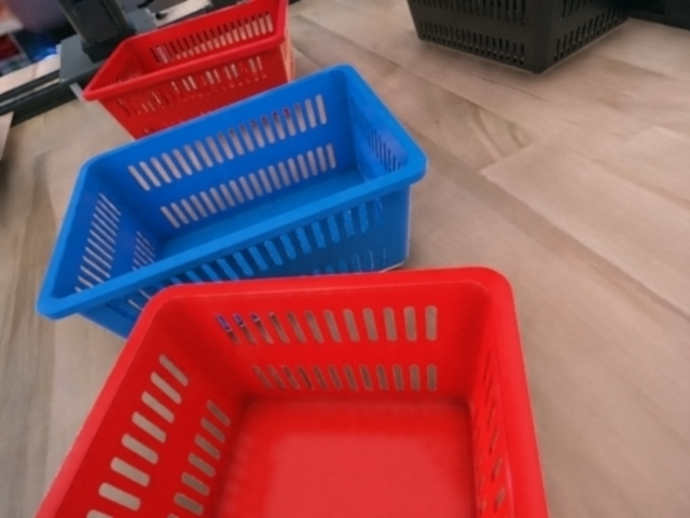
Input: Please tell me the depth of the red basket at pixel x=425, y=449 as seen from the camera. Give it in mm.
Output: 150 millimeters
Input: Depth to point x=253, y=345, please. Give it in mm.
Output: 156 millimeters
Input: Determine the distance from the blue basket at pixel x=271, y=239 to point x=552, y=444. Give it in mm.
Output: 122 millimeters
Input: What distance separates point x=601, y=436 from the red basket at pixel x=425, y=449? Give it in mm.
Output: 57 millimeters
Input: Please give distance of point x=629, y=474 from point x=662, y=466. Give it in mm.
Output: 10 millimeters
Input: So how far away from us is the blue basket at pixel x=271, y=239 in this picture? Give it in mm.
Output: 168 millimeters
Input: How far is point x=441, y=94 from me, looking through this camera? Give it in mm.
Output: 314 millimeters
